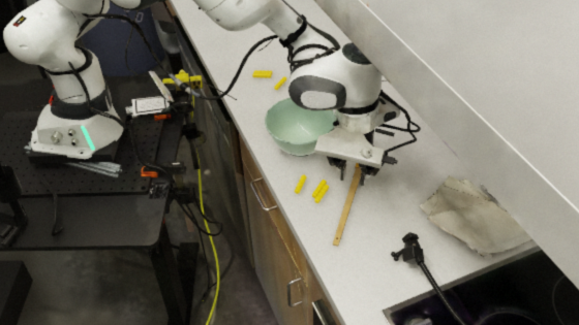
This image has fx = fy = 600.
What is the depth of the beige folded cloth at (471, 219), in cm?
121.3
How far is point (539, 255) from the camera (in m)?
1.189
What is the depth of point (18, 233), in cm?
134.8
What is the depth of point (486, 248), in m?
1.200
